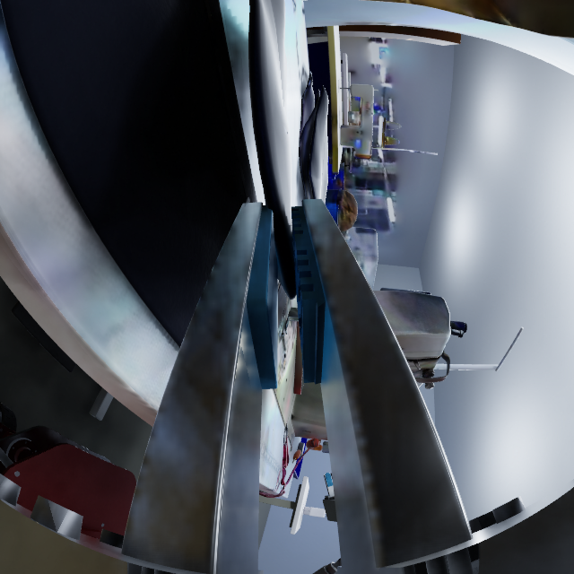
(1) How close are the fingertips to the fabric pouch at pixel (317,182), distance-wise? I need it in mm. Just the number.
Solution: 362
